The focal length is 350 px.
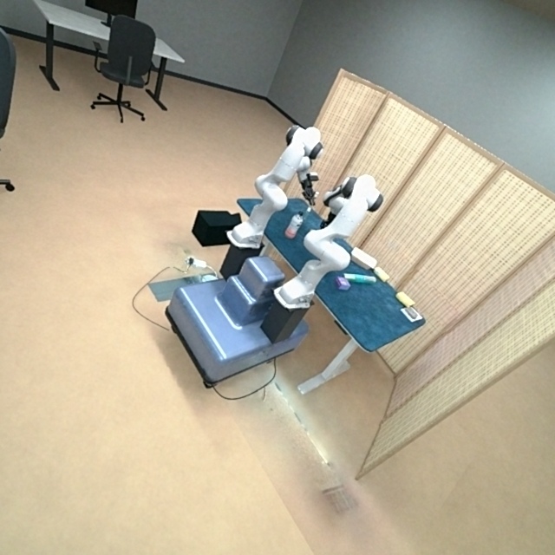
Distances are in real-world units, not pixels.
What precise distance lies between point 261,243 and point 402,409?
1.420 meters

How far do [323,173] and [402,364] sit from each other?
66.36 inches

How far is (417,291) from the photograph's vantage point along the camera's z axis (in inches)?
106.44

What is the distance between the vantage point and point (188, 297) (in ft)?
6.808

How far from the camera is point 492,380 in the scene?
1477mm

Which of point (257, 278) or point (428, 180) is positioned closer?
point (257, 278)

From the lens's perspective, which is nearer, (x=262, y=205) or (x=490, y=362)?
(x=490, y=362)

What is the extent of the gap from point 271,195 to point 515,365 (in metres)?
1.370

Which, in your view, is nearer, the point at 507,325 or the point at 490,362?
the point at 490,362

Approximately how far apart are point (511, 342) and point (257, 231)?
140.0 centimetres

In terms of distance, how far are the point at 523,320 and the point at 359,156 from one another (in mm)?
1756

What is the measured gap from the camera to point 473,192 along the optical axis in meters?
2.355

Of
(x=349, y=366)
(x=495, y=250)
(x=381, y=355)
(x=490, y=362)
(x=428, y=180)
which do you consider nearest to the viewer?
(x=490, y=362)

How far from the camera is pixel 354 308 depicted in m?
2.099

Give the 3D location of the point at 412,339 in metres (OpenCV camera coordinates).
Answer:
(1.067, 0.491, 2.762)

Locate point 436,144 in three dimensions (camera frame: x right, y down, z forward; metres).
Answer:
(1.137, -0.951, 2.493)

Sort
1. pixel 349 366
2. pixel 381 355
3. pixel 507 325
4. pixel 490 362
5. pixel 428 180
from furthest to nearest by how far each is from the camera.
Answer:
pixel 381 355, pixel 349 366, pixel 428 180, pixel 507 325, pixel 490 362

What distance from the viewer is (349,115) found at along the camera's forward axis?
255.5 cm

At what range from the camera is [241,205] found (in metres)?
2.461

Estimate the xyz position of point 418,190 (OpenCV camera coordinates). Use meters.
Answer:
(1.063, -0.658, 2.634)

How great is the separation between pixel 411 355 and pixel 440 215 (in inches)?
43.35

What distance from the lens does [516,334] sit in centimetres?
160.3

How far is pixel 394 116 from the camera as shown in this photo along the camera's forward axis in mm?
2604
